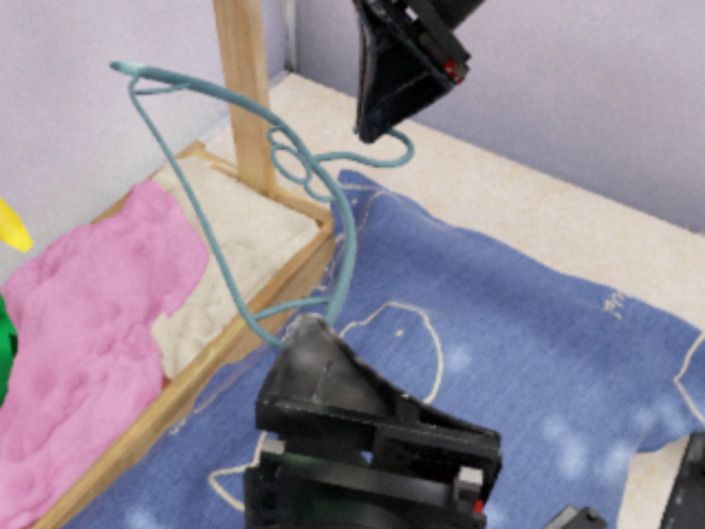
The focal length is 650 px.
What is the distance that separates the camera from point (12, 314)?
0.63 metres

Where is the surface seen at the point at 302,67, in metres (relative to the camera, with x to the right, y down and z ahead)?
(-0.084, -0.325, 1.138)

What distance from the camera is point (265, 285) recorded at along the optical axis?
0.70m

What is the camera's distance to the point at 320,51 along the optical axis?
1.10 m

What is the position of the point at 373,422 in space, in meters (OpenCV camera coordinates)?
(0.008, 0.064, 0.256)

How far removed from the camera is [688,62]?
2.655 feet

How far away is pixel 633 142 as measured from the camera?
2.966 feet

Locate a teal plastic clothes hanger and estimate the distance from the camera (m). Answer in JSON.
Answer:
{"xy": [311, 162], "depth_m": 0.481}

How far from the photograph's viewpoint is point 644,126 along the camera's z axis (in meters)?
0.88

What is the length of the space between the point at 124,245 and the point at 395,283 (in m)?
0.31

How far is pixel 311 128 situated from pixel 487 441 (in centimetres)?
77.9

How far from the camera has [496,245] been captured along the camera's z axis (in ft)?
2.26

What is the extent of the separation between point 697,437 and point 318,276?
1.449 feet

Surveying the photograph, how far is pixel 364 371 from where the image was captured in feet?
0.97

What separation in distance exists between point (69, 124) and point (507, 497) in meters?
0.64
